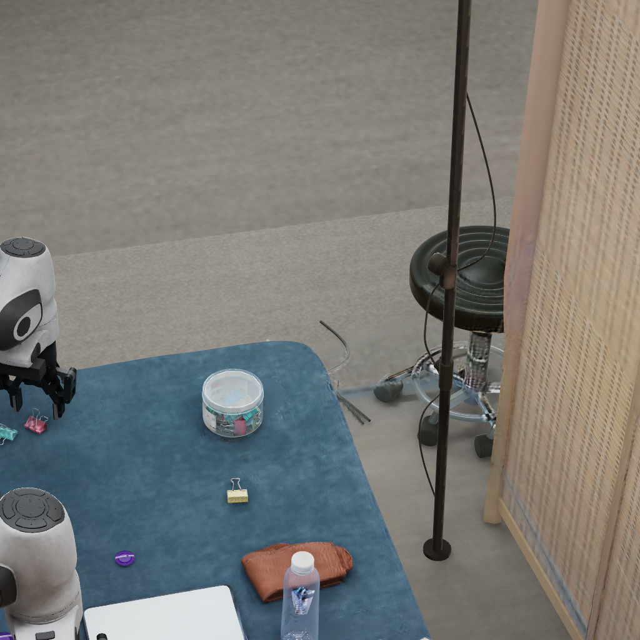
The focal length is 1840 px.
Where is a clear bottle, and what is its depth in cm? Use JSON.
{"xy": [294, 591], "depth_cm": 259.9}
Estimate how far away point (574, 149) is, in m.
3.213
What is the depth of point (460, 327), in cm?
387.0
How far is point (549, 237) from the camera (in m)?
3.395
